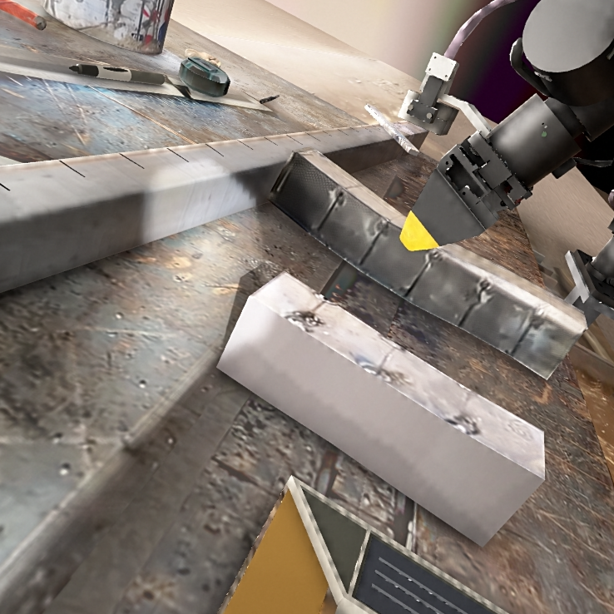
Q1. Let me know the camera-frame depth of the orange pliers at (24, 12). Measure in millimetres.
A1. 667 mm

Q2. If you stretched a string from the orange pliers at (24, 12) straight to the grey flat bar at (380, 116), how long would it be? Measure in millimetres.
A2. 541 mm

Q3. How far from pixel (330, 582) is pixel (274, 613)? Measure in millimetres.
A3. 28 mm

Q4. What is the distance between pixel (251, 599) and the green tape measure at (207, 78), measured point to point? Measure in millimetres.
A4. 703 mm

